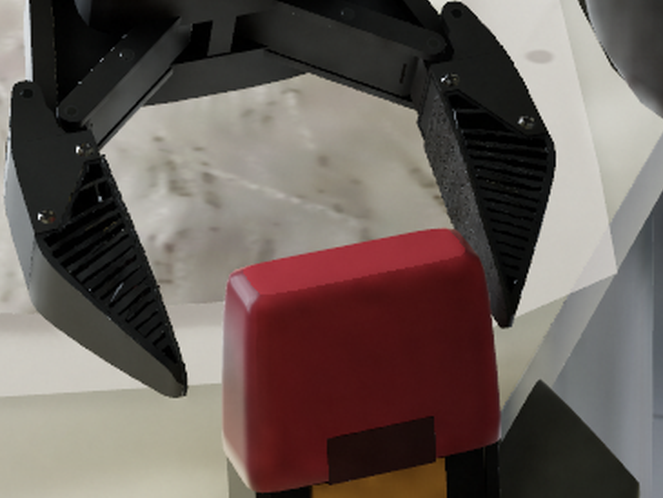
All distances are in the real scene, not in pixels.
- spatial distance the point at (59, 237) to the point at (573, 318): 22.1 cm
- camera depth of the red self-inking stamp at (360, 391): 101.9 cm
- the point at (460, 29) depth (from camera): 108.1 cm
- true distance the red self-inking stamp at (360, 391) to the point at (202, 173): 23.6 cm
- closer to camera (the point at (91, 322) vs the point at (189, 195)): the point at (91, 322)
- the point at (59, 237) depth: 102.5 cm
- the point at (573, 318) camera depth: 118.9 cm
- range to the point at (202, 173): 124.1 cm
